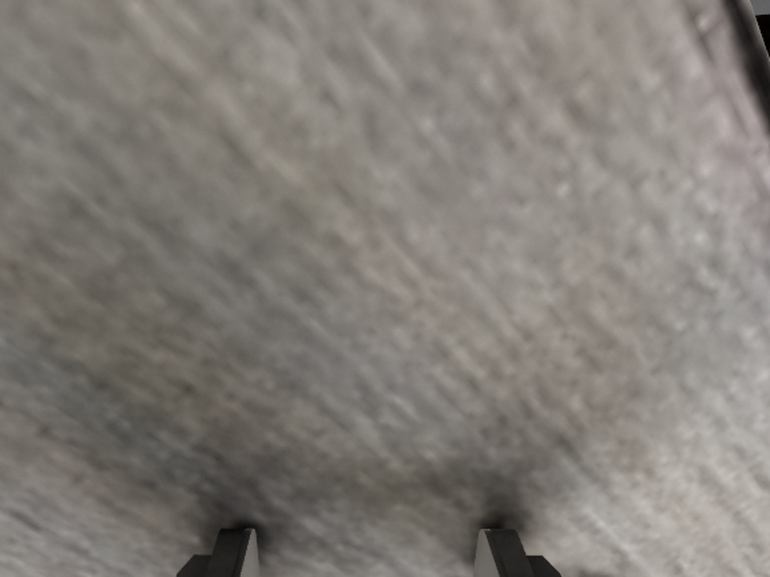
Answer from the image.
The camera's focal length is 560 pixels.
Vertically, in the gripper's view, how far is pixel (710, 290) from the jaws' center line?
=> up 60 mm
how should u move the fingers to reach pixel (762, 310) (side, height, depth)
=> right 72 mm, up 56 mm and forward 10 mm
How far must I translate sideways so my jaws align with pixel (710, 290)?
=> right 61 mm
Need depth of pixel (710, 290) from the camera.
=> around 100 mm
